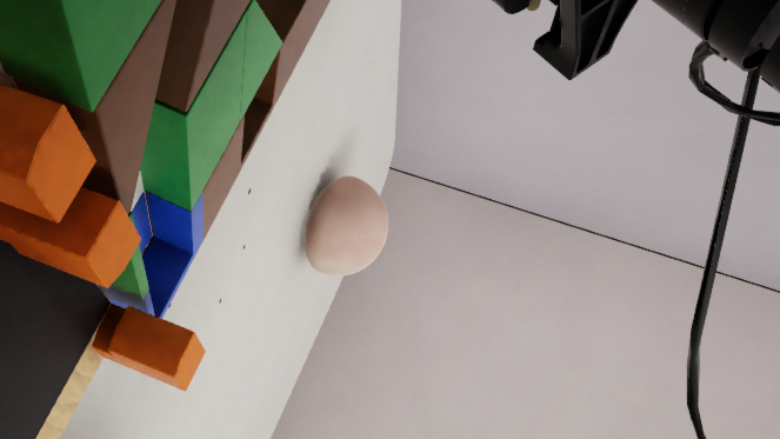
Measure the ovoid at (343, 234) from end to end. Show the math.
True span ≈ 6.6 cm
Opposite edges: (324, 273), (368, 185)
Span in the image = sqrt((368 - 324)^2 + (273 - 185)^2) = 98 px
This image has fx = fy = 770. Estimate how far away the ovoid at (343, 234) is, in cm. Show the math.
Depth = focal length * true span / span in the image = 770 * 6.6 / 98 = 51.9 cm
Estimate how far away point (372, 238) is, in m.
0.509
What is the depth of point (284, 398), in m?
0.655
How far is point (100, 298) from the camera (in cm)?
19.1
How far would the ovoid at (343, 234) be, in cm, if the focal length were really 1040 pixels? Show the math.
Depth = focal length * true span / span in the image = 1040 * 6.6 / 98 = 70.0 cm
